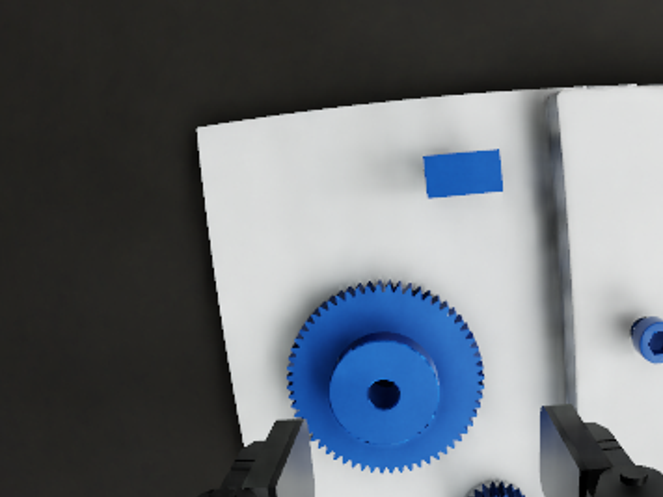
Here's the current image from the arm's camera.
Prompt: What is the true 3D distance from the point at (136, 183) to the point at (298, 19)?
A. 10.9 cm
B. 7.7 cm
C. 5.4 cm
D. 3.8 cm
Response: B

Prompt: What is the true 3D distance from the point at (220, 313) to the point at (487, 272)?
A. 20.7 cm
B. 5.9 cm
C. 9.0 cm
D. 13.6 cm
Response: C

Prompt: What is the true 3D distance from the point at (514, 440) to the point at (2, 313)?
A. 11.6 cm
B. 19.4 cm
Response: B

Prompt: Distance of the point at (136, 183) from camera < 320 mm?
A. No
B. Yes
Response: B

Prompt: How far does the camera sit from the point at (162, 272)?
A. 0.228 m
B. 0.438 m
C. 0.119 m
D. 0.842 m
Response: A

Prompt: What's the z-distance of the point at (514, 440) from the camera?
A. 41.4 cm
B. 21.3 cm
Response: B

